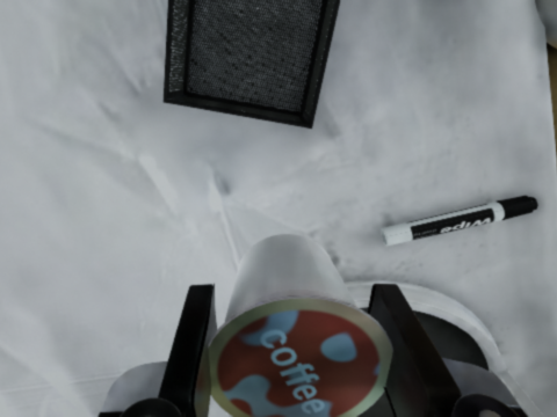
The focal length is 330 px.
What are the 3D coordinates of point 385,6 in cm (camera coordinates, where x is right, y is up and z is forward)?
(7.7, 14.7, 24.6)

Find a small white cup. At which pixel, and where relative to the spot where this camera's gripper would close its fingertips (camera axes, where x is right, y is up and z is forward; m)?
(311,344), offset (0.004, -0.005, -0.021)

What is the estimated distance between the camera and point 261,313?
79 mm

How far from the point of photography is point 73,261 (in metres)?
0.320

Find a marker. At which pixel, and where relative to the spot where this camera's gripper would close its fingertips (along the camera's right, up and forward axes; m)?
[463, 214], offset (0.155, 0.024, 0.192)

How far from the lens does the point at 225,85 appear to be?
26.3 centimetres

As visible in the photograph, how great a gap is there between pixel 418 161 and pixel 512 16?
0.116m

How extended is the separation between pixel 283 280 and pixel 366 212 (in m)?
0.233

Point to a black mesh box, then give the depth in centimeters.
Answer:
(310, 82), 25.9 centimeters

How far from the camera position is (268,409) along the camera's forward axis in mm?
94

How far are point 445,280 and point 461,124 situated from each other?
154 millimetres

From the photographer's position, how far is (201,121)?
273 mm

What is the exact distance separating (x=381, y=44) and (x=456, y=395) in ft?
0.824

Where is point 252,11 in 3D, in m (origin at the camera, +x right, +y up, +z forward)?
(-0.020, 0.145, 0.242)

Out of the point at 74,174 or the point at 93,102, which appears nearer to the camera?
the point at 93,102

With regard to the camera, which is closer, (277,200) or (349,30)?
(349,30)

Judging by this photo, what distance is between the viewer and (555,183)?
0.286 m

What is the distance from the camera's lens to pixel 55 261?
319mm

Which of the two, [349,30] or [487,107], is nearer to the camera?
[349,30]

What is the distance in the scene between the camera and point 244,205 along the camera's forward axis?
0.303 m
